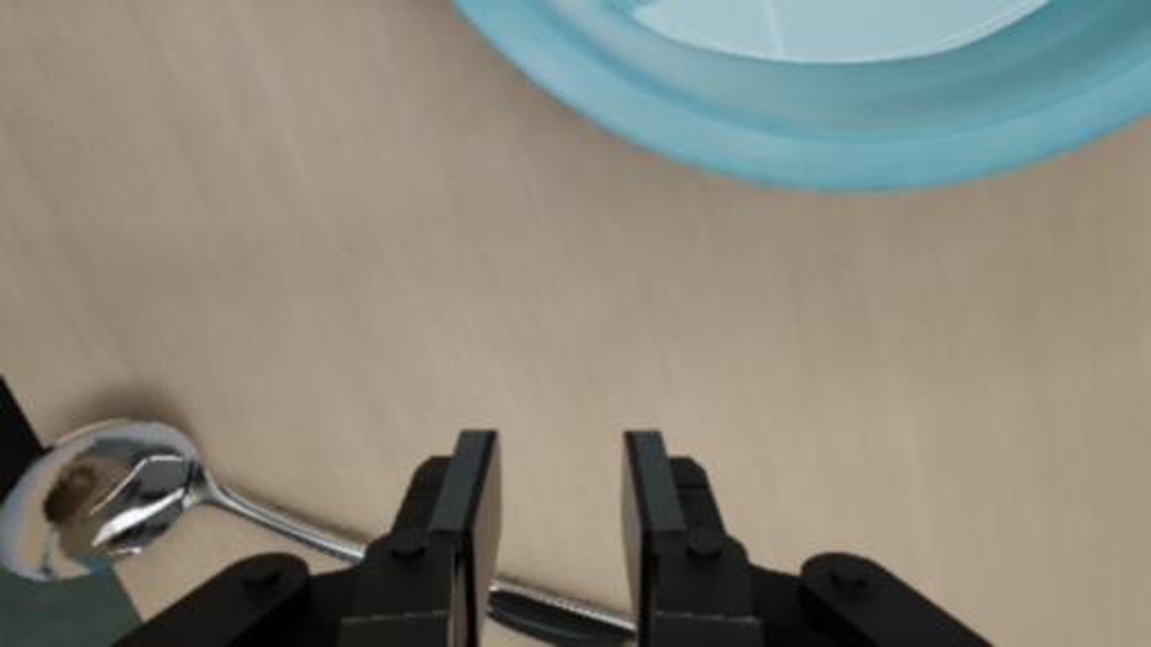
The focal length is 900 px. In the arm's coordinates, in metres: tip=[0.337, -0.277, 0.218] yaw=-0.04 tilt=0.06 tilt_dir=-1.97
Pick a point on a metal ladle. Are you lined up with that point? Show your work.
Metal ladle: pixel (113, 472)
Where the gripper would land: (578, 226)
Offset right in the picture ≈ -0.186 m
Offset up in the picture ≈ -0.100 m
Picture right, in the arm's axes = (cos(yaw), sin(yaw)) = (cos(-0.04), sin(-0.04)) = (0.999, -0.040)
Picture up, in the arm's axes = (-sin(yaw), cos(yaw)) = (0.040, 0.999)
Move = offset right × picture right + offset up × picture up = -0.186 × (0.999, -0.040) + (-0.100) × (0.040, 0.999) = (-0.190, -0.092) m
New position = tip + move = (0.337, -0.277) + (-0.190, -0.092) = (0.147, -0.369) m
Length of the move = √((-0.190)² + (-0.092)²) = 0.211 m
Lined up (within 0.02 m)? 0.211 ≥ 0.02, so no
